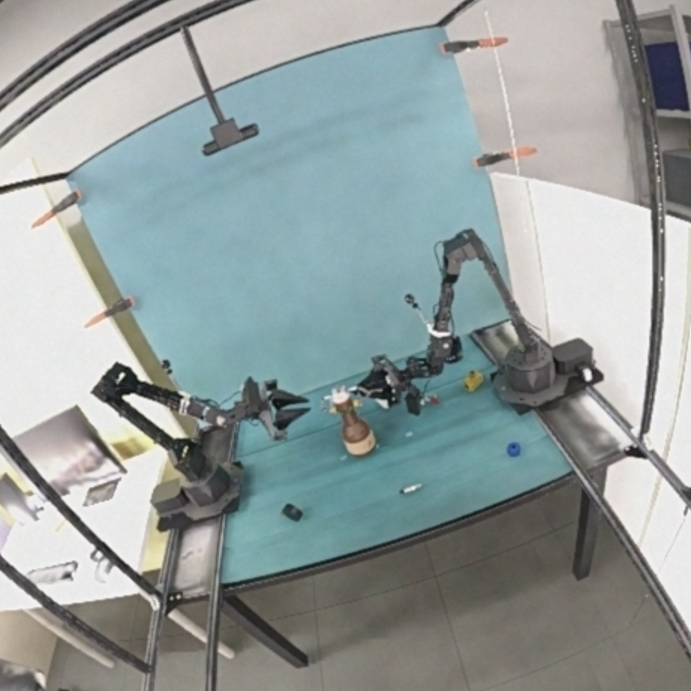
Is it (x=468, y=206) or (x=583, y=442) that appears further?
(x=468, y=206)

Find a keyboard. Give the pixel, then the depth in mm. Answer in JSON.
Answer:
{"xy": [50, 576], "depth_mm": 1032}

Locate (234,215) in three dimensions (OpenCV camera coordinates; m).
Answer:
(-0.327, -0.388, 1.184)

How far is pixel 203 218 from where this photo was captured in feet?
3.858

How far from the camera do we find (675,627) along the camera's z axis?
0.415m

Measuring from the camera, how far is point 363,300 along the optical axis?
1.345 metres

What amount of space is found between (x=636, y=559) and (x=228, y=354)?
1.272 metres

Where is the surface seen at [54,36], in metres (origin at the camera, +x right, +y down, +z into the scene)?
(-1.162, -1.273, 1.101)

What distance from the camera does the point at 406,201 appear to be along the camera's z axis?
47.93 inches

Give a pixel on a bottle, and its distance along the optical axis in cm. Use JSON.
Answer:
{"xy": [358, 445], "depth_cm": 104.9}

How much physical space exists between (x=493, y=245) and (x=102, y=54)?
1.635 metres

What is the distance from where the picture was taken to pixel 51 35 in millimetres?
1094

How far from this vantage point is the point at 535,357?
975mm

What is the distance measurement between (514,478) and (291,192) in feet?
3.164

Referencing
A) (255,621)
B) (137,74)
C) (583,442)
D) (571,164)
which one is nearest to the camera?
(583,442)

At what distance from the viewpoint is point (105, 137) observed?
1339 millimetres

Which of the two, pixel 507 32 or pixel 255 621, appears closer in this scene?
pixel 255 621

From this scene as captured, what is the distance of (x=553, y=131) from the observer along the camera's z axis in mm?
1489

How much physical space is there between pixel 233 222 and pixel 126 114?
745 millimetres
